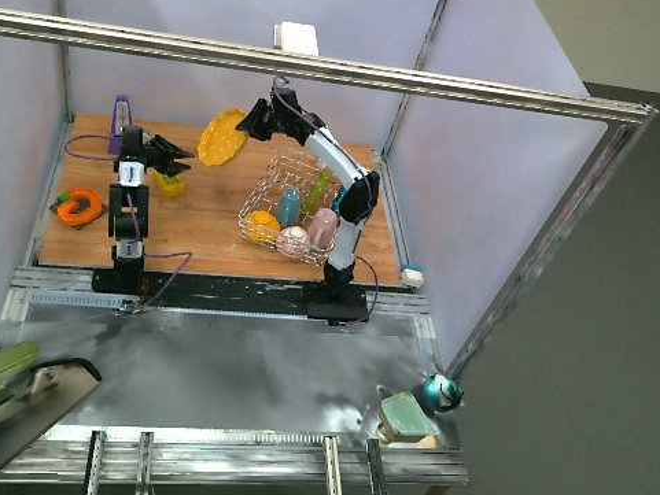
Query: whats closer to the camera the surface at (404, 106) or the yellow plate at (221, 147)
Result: yellow plate at (221, 147)
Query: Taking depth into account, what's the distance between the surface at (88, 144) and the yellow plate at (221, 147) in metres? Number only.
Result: 0.59
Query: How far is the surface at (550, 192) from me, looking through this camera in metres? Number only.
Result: 1.47
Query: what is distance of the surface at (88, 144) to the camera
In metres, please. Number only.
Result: 2.25
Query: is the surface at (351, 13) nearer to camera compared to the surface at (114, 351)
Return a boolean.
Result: False
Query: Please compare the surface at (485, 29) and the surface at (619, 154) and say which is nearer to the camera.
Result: surface at (619, 154)
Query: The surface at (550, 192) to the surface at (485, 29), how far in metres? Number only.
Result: 0.64
